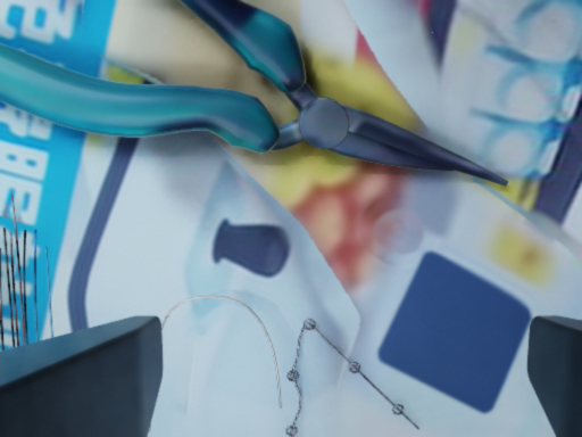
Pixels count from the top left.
The spot at (462, 436) lies at a distance from the teal handled pliers at (125, 109) of about 15.5 centimetres.
From the spot at (410, 9) to the spot at (202, 107) it is 6.9 centimetres.
The straight-line distance between the spot at (223, 220) and the spot at (376, 203) is 4.9 centimetres.
